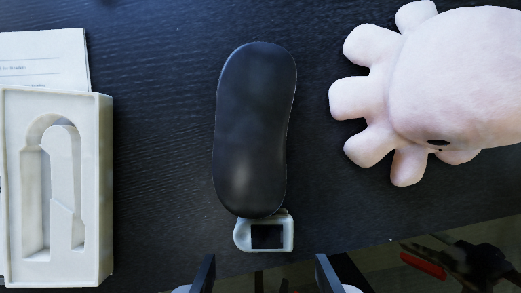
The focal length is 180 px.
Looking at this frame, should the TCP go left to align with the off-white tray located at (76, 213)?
Yes.

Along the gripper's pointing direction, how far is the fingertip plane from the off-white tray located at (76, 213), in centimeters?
~4.2 centimeters.

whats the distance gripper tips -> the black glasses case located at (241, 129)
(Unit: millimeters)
~110 millimeters.

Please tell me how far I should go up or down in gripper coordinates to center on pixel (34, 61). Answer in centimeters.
18.3 centimeters up.

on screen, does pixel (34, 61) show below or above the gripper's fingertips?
Above.

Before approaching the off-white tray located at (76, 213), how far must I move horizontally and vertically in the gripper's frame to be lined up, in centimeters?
20.0 centimeters left, 1.8 centimeters up.

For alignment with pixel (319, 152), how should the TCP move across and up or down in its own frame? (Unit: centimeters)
6.5 centimeters right, 8.2 centimeters up.

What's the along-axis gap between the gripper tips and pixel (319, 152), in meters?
~0.062 meters.

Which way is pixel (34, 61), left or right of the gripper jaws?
Left.

